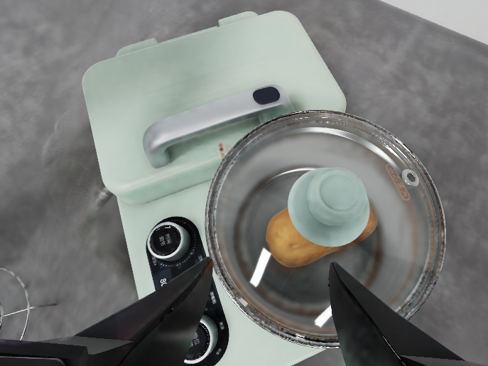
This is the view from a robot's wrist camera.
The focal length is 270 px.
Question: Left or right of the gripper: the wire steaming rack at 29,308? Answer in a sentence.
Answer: From the hand's current position, the wire steaming rack is to the left.

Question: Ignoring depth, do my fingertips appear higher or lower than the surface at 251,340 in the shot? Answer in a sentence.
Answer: In the shot, the fingertips appear higher than the surface at 251,340.

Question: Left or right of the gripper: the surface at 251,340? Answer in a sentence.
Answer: From the hand's current position, the surface at 251,340 is to the left.

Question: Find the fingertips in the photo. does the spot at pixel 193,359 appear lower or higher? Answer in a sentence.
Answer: In the photo, the spot at pixel 193,359 appears lower than the fingertips.

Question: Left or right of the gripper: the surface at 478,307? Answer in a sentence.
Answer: From the hand's current position, the surface at 478,307 is to the right.

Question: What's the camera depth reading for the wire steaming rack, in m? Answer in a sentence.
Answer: The camera is separated from the wire steaming rack by 0.267 meters.

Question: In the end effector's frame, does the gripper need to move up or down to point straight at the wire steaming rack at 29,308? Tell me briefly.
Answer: It's down in the gripper's frame.

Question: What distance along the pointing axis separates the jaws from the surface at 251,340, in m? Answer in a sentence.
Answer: The along-axis distance from the fingertips to the surface at 251,340 works out to 0.076 meters.

